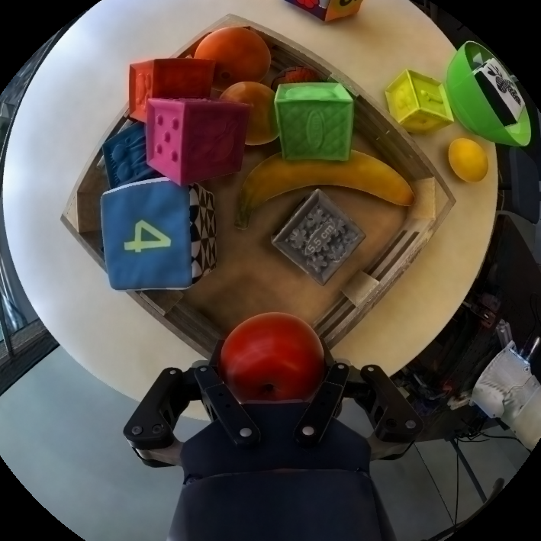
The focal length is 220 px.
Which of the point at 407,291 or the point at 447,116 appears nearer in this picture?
the point at 447,116

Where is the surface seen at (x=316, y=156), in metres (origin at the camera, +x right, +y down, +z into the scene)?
(0.037, -0.090, 0.157)

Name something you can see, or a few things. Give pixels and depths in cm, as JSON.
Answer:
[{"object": "lime yellow block", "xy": [415, 100], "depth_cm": 13.5}, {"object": "yellow fruit", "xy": [461, 156], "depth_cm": 16.1}, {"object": "red block", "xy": [176, 75], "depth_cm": 10.7}, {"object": "grey block", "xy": [320, 239], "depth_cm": 16.2}, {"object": "blue block", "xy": [149, 221], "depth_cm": 13.5}, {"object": "yellow banana", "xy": [297, 173], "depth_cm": 16.8}]

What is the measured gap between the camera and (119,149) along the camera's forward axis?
0.455 ft

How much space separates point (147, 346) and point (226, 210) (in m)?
0.204

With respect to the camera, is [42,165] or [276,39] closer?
[276,39]

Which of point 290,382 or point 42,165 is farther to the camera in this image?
point 42,165

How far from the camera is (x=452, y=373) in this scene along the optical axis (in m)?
0.309

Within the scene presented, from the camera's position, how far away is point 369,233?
8.43 inches

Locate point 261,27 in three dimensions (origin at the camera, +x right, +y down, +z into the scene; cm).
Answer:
(-0.6, -23.1, 11.6)

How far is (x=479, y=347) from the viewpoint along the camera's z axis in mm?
298

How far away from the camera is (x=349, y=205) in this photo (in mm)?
207

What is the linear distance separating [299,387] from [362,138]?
23.5cm

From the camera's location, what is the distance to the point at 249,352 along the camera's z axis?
12.4 cm

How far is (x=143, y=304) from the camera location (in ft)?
0.579

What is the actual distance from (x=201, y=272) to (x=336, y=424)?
5.11 inches

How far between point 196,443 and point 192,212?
13.2cm

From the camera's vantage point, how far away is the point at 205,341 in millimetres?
206
